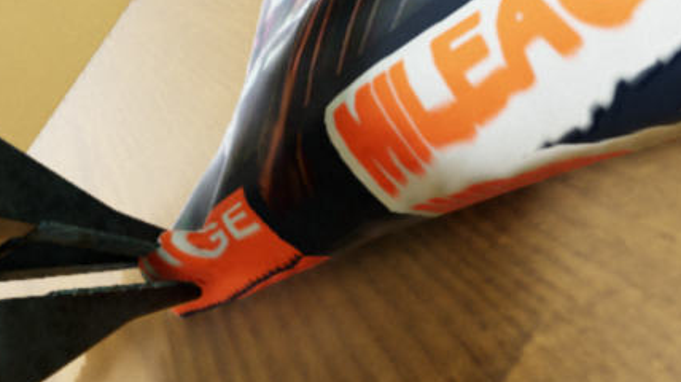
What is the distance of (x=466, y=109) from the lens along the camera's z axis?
0.146 metres

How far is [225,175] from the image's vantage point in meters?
0.209

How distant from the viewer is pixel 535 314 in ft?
0.469

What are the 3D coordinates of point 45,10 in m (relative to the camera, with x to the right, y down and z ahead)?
(-0.207, -0.128, 0.562)

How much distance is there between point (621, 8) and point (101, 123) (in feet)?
1.222

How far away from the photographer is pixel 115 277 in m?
0.299

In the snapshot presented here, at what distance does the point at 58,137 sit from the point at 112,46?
2.92 inches

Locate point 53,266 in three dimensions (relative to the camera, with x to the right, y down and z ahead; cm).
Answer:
(-7.7, 2.0, 21.2)

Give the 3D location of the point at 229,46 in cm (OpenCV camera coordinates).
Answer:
(-4.7, -6.0, 34.8)

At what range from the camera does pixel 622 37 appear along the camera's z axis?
12.7cm

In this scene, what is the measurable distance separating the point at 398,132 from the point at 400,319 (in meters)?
0.037

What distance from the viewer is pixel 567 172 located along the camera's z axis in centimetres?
15.7

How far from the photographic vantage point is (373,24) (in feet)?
0.530

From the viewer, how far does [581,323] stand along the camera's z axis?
135mm

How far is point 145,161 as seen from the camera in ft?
1.149

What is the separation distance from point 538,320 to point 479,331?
0.012 metres

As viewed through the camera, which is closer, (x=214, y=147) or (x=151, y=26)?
(x=214, y=147)

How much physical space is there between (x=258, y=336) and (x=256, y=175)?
0.041 m

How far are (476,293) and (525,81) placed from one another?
0.040 meters
